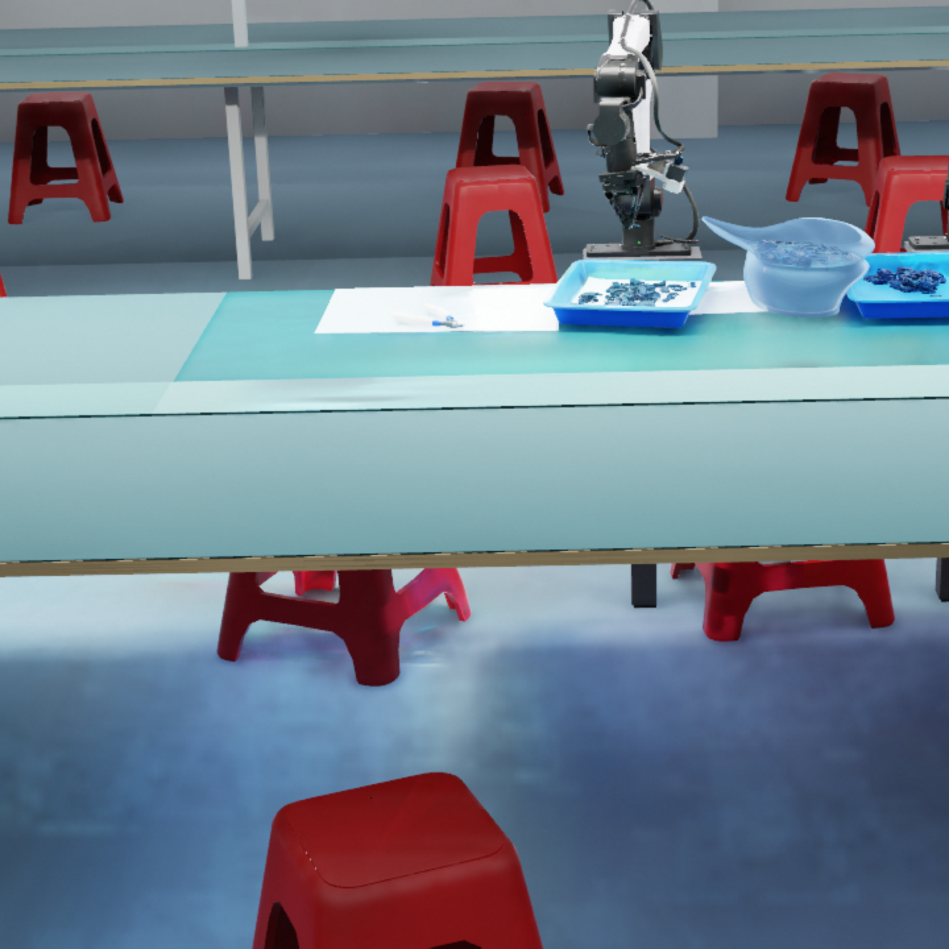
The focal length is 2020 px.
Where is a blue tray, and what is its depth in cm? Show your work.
Location: (655, 314)
Edges: (549, 291), (703, 294)
Apparent size = √((703 - 549)² + (294 - 291)²) = 154 px
Actual size ≈ 26.4 cm
Depth = focal length · actual size / apparent size = 2020 · 26.4 / 154 = 346.3 cm
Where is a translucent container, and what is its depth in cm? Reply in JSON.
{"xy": [784, 280], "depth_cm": 339.8}
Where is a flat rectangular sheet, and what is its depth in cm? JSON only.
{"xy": [369, 311], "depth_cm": 352.2}
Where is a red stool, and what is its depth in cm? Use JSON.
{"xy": [371, 606], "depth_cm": 374.6}
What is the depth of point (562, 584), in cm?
420.4
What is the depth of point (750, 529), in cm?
250.9
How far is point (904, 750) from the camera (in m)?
3.48
